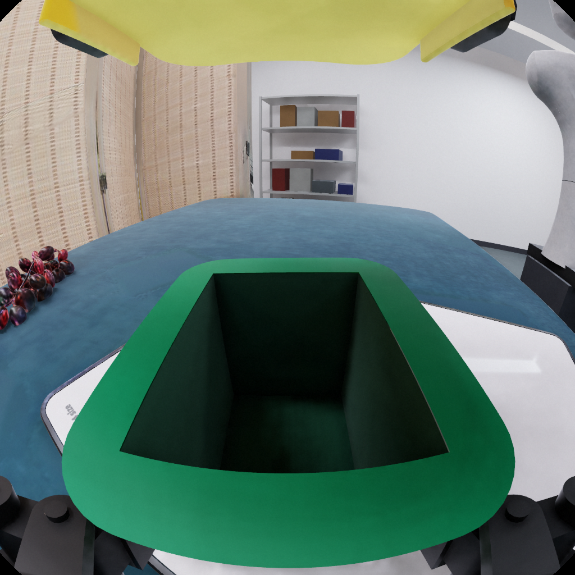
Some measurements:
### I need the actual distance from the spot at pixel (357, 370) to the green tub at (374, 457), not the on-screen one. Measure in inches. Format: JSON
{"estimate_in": 1.1}

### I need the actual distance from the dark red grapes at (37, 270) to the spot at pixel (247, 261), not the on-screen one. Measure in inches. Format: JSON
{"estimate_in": 11.3}

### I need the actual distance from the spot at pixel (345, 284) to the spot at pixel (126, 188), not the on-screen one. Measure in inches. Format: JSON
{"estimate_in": 37.2}

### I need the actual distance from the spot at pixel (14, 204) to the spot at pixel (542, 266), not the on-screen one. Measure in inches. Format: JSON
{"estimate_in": 41.8}

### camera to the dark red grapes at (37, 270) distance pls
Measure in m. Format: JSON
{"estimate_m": 0.207}

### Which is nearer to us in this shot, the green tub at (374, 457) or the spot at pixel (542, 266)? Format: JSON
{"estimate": "green tub at (374, 457)"}

